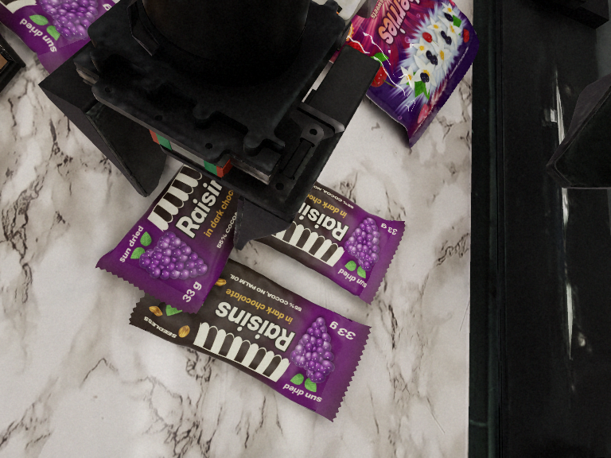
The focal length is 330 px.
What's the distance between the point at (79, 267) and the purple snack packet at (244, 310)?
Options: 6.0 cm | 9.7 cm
9.7 cm
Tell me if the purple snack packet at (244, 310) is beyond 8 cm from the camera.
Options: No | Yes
Yes
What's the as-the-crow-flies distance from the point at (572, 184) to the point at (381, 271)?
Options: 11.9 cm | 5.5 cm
11.9 cm
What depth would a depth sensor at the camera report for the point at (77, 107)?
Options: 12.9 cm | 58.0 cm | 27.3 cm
12.9 cm
